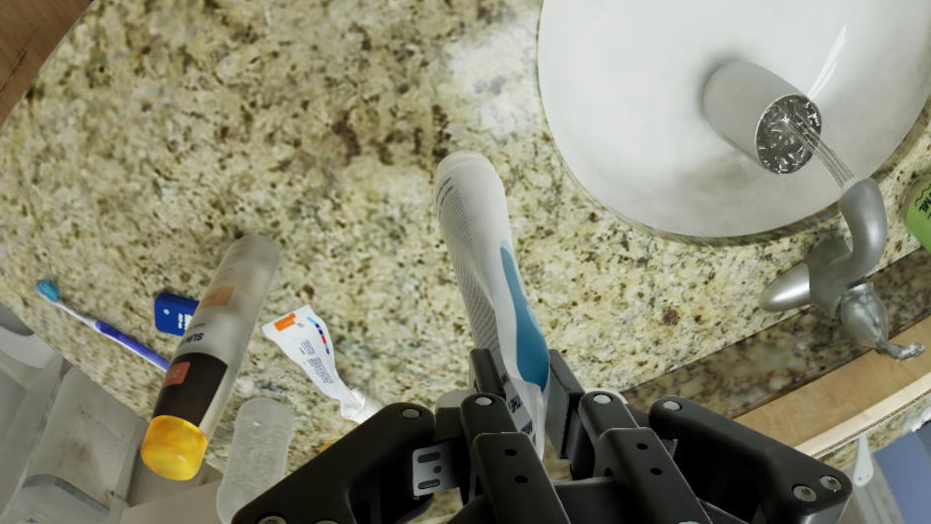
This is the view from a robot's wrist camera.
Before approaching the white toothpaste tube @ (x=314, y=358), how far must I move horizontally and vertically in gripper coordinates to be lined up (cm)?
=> 12.5 to the left, 10.0 down
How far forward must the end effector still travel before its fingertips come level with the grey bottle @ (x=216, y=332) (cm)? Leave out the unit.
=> 10.4
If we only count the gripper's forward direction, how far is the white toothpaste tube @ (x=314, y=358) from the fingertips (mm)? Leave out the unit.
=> 248
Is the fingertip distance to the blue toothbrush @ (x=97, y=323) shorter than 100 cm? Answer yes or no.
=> Yes
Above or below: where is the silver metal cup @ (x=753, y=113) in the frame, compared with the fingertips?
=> Above
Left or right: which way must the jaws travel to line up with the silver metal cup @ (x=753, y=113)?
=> right
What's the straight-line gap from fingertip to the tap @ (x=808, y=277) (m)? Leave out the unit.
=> 0.390
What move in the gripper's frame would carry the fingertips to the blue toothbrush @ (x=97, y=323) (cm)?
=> 33.9 to the left, 6.1 down, 23.1 forward
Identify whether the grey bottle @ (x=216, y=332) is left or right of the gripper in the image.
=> left
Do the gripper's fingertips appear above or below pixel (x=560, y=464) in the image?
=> Above
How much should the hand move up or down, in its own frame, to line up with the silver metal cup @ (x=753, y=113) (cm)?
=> 13.2 up
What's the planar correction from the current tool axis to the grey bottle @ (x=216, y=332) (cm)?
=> 15.1 to the left, 2.3 down
